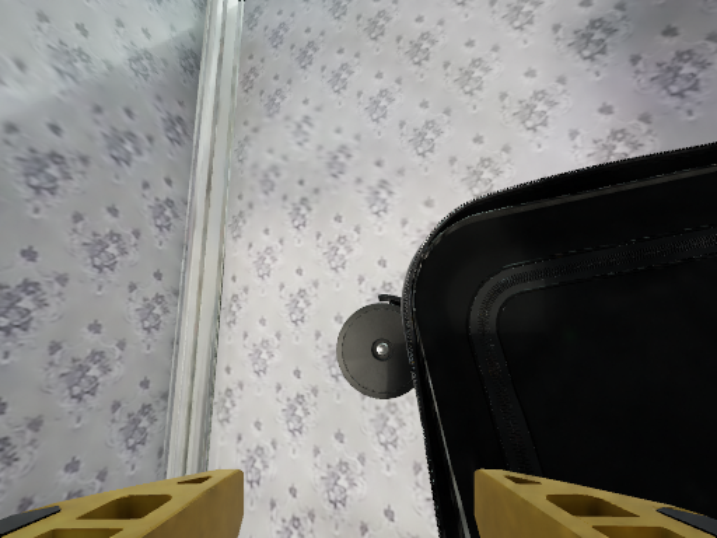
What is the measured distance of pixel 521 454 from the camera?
4.85 inches

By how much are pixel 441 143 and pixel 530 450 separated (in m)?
0.32

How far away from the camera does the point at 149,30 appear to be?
39.4 cm

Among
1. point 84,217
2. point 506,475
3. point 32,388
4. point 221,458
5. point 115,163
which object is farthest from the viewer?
point 221,458

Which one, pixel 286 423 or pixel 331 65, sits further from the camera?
pixel 331 65

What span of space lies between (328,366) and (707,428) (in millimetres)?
293

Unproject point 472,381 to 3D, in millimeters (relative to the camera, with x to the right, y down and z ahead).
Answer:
(53, 52, 134)

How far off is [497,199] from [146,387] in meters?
0.42

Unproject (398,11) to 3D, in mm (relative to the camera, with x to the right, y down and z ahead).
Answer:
(55, -355, 402)

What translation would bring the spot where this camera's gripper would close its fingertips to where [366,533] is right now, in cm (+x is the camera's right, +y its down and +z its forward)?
(0.8, 21.0, 22.0)

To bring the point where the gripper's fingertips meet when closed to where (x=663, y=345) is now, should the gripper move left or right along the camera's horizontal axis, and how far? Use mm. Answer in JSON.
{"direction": "right", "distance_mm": 137}

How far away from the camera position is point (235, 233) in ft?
1.46

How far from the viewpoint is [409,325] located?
0.13 m

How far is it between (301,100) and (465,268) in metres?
0.41

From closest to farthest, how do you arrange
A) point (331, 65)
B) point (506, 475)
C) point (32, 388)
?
point (506, 475)
point (32, 388)
point (331, 65)

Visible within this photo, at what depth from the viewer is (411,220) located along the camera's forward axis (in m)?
0.34

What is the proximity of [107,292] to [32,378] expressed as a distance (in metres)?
0.10

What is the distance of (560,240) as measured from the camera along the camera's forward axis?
14.8 cm

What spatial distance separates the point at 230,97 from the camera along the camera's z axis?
50.1cm

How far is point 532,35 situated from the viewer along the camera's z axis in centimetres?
32.6

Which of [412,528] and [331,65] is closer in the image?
[412,528]

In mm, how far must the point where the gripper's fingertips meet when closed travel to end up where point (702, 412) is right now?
152

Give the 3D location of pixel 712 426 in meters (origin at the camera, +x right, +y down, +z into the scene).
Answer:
(0.147, 0.065, 0.121)

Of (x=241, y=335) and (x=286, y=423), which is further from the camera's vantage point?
(x=241, y=335)

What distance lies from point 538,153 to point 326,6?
406mm

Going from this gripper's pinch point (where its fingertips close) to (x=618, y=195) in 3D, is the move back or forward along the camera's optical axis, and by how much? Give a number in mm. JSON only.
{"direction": "forward", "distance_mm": 66}

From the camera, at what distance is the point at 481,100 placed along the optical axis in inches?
13.19
